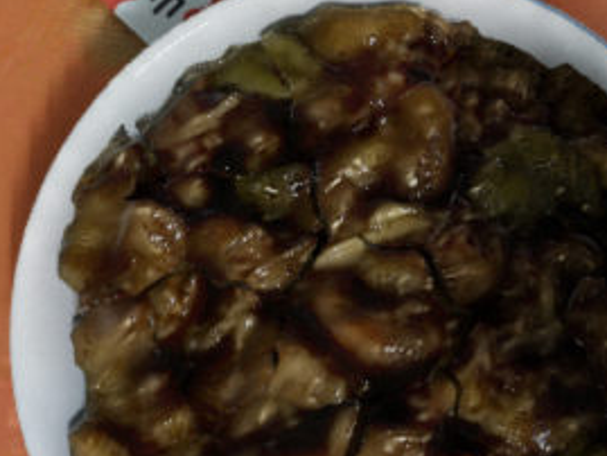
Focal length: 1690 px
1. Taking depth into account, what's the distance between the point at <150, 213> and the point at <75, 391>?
Approx. 2 inches
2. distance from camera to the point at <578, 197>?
Approx. 16 inches
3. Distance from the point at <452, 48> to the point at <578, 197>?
Approx. 2 inches
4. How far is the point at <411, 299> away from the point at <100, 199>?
Approx. 3 inches
